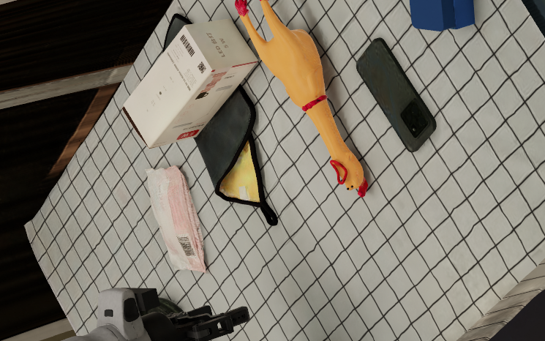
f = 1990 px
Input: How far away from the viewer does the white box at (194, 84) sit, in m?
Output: 2.9 m
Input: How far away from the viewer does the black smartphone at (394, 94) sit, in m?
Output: 2.7 m
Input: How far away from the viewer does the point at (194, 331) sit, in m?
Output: 2.7 m
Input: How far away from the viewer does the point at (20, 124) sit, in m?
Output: 3.8 m
